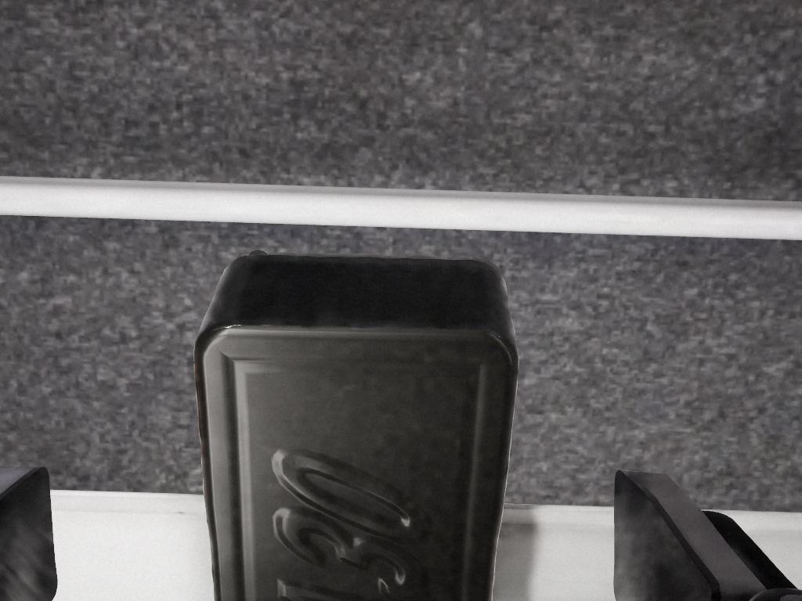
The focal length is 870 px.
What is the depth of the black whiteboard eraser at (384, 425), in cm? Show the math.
Actual span ≈ 4.9 cm
Endpoints: (198, 425), (512, 425)
Apparent span = 512 - 198 = 314 px
Depth = focal length * actual span / apparent span = 870 * 4.9 / 314 = 13.6 cm
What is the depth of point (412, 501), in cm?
14.2
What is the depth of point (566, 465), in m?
1.057
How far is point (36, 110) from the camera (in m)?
0.918
